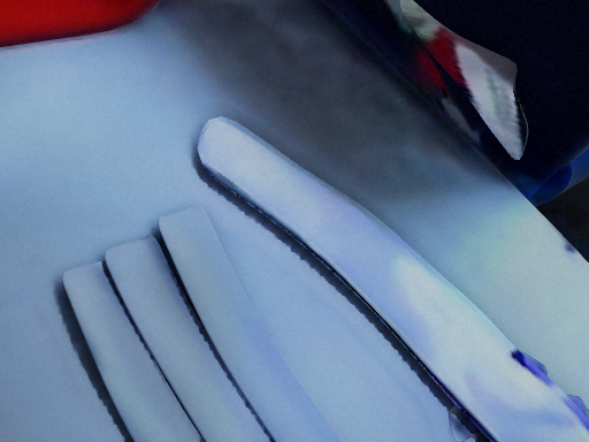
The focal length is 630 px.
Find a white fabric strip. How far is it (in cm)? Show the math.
Pixel: (146, 405)
Edges: (100, 374), (148, 348)
Apparent size = sqrt((148 - 100)**2 + (374 - 348)**2) = 55 px
Real size ~ 3.6 cm
Distance = focal length * real size / apparent size = 630 * 3.6 / 55 = 41.2 cm
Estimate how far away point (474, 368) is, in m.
0.45
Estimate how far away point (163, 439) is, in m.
0.41
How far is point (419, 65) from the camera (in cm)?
56.3
